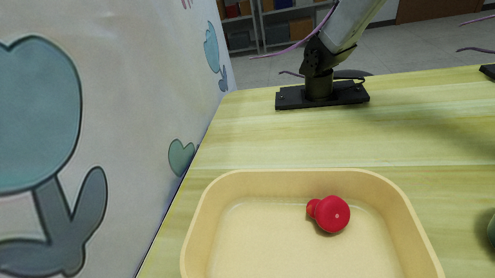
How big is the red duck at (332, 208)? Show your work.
Physical size ≈ 4.4 cm
Endpoints: (317, 223), (342, 199)
Apparent size = √((342 - 317)² + (223 - 199)²) = 35 px
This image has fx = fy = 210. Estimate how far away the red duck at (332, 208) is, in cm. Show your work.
Depth = focal length × physical size / apparent size = 210 × 4.4 / 35 = 26.4 cm
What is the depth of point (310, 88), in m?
0.49
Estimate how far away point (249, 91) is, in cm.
63.8
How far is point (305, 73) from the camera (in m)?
0.46
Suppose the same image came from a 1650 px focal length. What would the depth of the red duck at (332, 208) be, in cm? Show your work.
Depth = focal length × physical size / apparent size = 1650 × 4.4 / 35 = 207.4 cm
